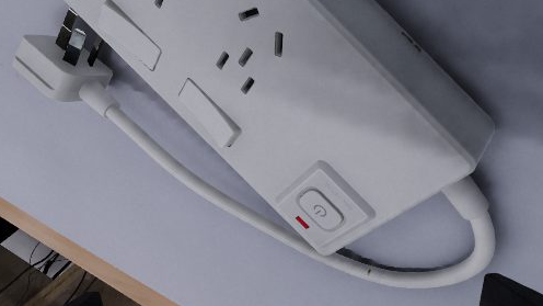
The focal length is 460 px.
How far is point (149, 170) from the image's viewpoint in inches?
11.26

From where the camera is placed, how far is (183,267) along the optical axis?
13.09 inches

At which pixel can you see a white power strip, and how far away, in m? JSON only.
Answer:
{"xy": [345, 172], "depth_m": 0.162}

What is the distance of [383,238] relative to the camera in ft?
0.675

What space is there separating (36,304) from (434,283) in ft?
5.527

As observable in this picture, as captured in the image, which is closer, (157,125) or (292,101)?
(292,101)

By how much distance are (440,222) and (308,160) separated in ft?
0.202

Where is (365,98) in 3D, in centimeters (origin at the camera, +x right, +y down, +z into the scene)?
(2.9, -1.7, 14.1)

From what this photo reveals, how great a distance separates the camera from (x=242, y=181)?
0.241 m

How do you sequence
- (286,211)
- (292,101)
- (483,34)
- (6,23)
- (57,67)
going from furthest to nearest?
(6,23) > (57,67) > (286,211) > (292,101) > (483,34)

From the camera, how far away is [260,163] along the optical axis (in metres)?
0.186

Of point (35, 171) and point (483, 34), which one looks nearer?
point (483, 34)

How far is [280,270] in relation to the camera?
26.6 centimetres

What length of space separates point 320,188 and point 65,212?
30.1cm

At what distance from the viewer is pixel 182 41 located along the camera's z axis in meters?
0.173

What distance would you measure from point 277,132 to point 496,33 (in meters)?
0.079

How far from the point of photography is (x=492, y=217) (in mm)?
168

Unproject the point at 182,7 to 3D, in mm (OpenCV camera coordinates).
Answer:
(-31, -51, 164)
